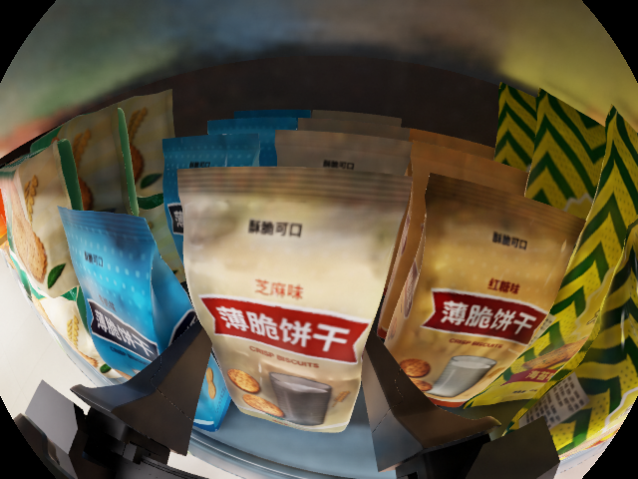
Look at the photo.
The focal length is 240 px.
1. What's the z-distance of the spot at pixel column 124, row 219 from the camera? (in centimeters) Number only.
6.9
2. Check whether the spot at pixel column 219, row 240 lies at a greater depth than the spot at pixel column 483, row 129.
No.
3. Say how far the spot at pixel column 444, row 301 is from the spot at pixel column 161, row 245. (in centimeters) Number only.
24.7
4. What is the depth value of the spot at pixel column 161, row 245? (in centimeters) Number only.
21.4
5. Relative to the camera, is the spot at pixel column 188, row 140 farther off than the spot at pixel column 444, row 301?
Yes.
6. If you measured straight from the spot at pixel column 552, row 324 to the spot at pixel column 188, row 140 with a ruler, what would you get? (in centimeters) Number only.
26.4
